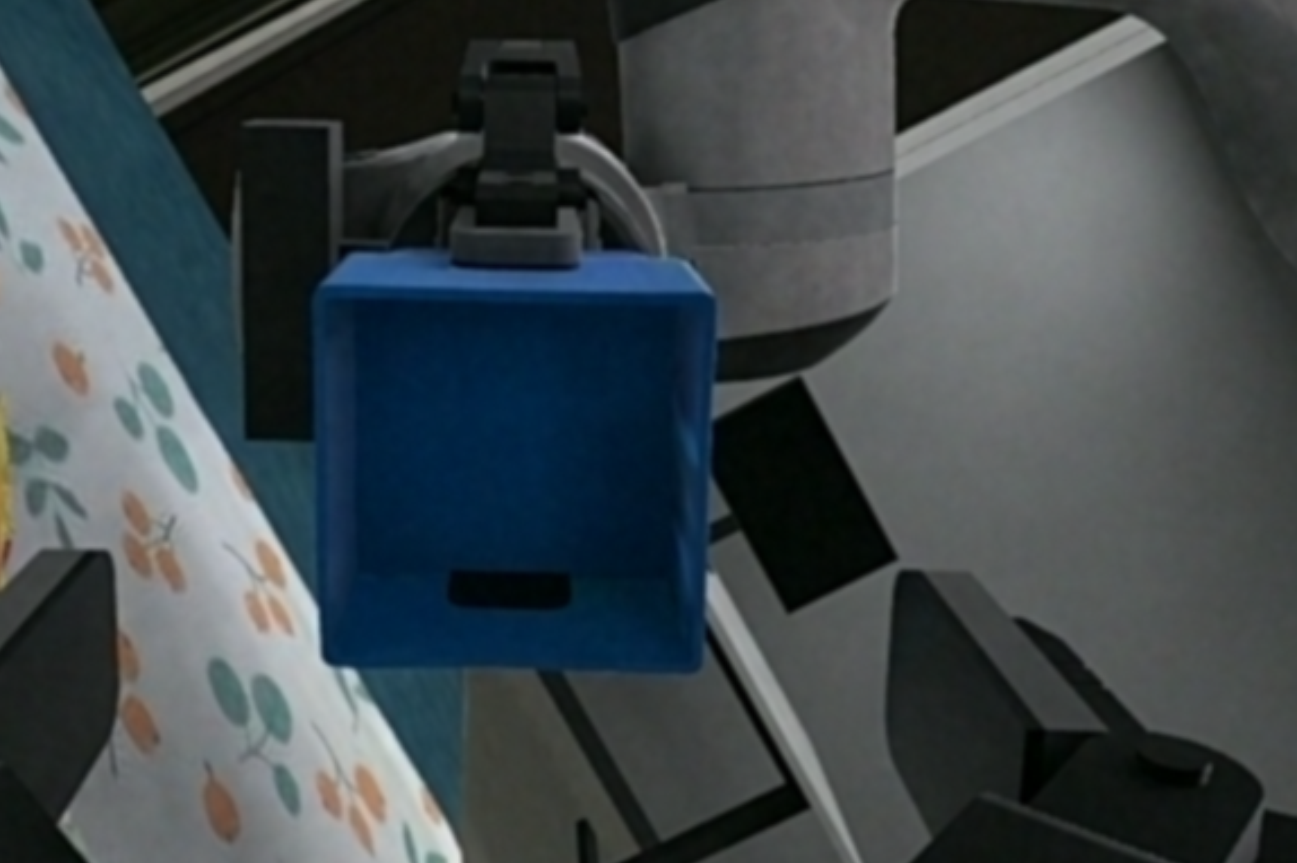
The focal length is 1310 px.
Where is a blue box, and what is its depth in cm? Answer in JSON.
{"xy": [423, 394], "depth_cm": 23.7}
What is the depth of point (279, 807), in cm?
53.4
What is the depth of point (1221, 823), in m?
0.090
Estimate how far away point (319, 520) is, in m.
0.205
